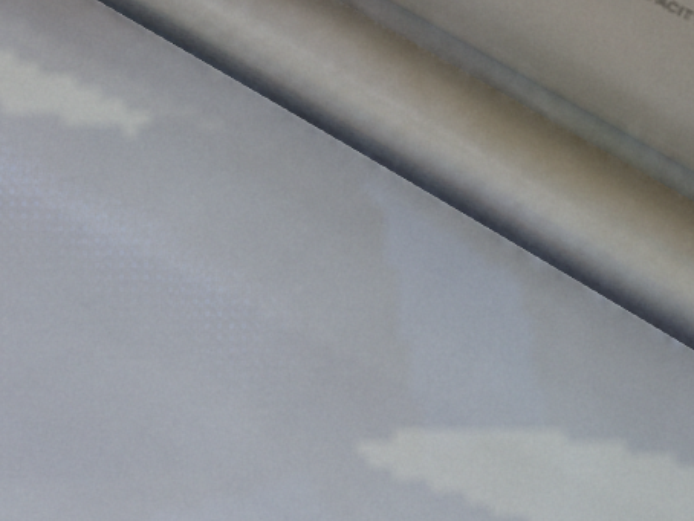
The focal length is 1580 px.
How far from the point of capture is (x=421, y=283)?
0.999 ft

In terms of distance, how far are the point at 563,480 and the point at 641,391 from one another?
0.030m

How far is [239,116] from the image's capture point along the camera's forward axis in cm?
32.5

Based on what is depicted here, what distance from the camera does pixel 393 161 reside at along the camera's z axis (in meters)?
0.332

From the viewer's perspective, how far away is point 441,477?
27.3 centimetres

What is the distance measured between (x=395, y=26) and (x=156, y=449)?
4.84 inches

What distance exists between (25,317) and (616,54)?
0.127m

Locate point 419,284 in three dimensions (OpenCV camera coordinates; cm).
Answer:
(1.4, 0.5, 30.4)

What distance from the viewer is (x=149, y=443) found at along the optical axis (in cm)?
26.3

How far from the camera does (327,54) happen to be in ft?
1.115

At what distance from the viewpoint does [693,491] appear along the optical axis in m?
0.284

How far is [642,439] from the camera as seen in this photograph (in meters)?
0.290

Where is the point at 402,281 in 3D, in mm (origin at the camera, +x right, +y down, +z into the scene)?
(11, 4, 304)

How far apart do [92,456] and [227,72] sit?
0.367ft

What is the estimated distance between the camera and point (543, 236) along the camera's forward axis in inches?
12.74

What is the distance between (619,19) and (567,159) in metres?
0.034

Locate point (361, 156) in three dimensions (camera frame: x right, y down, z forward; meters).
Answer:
(0.003, -0.021, 0.326)
